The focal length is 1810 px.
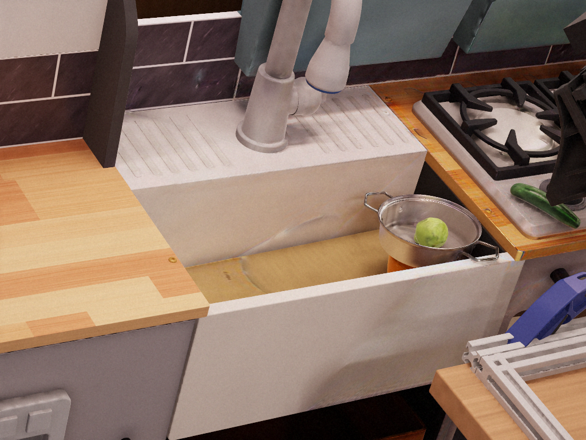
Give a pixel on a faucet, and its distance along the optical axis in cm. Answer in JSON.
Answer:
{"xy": [330, 55], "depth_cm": 151.6}

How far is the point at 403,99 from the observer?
182.3 centimetres

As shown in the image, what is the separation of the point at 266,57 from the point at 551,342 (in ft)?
1.281

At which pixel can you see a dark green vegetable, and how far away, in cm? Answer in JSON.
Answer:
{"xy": [566, 213], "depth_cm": 167.4}

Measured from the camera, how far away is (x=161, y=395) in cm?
154.0

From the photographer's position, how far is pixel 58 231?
1.525 meters

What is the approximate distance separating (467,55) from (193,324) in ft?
1.717

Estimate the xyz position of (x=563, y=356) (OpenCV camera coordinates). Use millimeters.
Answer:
(227, 114, 1511)

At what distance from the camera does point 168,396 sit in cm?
154.6

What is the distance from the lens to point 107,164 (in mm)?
1611

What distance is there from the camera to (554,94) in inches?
62.24

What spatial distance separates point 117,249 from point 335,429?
1.588ft

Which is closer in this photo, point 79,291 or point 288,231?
point 79,291

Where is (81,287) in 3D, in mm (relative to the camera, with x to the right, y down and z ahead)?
(-172, 55, 1472)

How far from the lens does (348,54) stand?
4.998 feet

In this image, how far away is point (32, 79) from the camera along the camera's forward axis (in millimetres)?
1571

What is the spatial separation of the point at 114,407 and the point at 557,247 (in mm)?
447

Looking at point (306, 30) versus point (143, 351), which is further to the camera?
point (306, 30)
